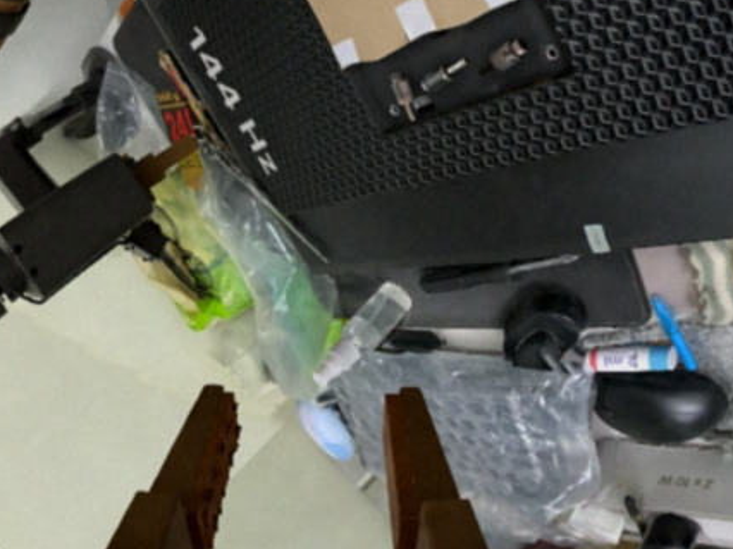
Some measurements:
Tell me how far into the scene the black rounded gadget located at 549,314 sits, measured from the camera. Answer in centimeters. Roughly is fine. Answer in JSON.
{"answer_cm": 34}

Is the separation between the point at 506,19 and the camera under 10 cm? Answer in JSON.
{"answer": false}

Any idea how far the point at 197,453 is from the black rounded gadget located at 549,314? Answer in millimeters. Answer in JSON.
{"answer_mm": 290}

